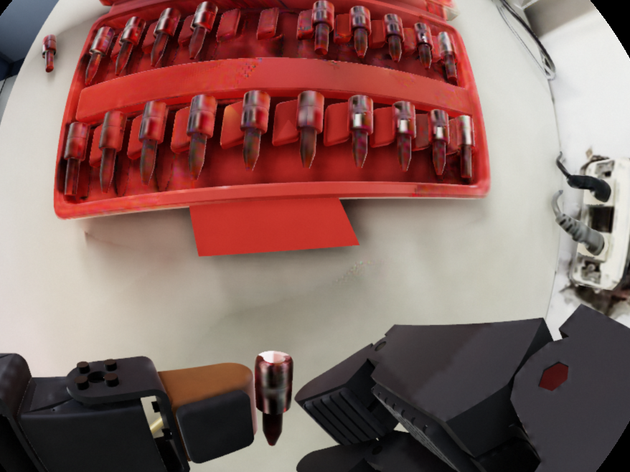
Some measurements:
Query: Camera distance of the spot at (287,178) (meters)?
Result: 0.115
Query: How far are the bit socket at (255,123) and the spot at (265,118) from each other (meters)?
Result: 0.006
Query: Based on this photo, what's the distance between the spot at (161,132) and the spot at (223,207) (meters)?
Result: 0.046
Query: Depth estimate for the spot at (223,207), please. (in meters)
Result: 0.100
